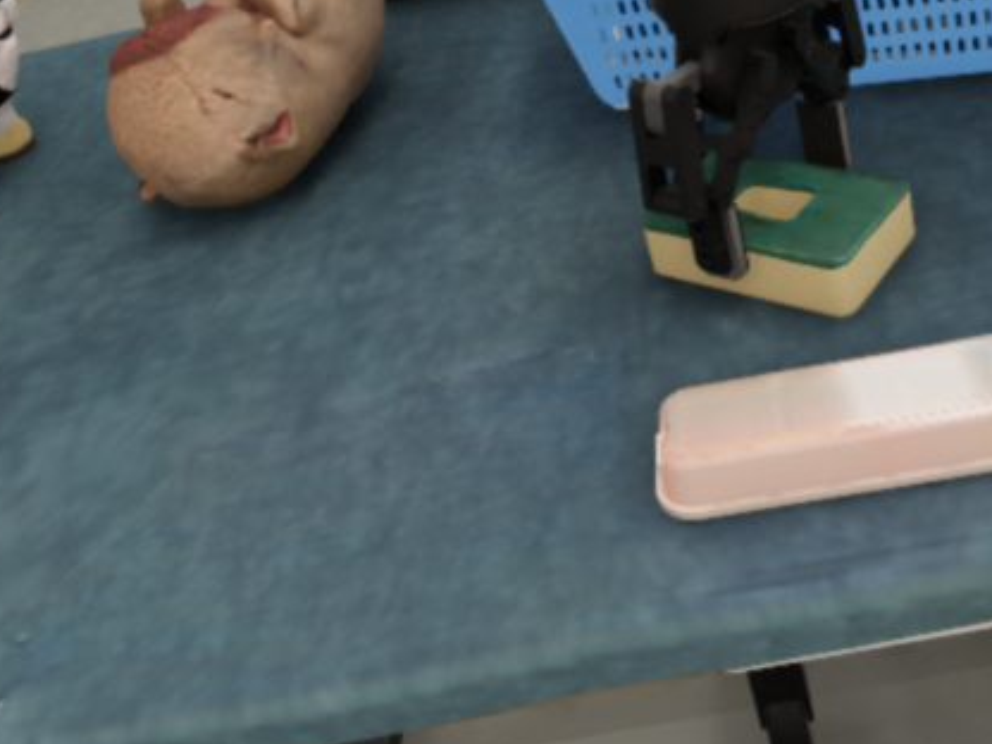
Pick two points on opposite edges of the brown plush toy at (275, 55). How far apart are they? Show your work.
Physical span ≈ 18.3 cm
Edge pixels: (113, 140), (383, 0)
Span in the image = √((383 − 113)² + (140 − 0)²) = 304 px
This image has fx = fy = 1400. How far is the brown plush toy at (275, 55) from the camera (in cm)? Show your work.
Depth = focal length × physical span / span in the image = 1400 × 18.3 / 304 = 84.3 cm
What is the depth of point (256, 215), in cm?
79.5
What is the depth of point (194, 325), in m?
0.707
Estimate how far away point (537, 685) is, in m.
0.488
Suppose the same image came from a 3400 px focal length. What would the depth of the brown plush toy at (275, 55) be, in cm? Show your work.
Depth = focal length × physical span / span in the image = 3400 × 18.3 / 304 = 204.7 cm
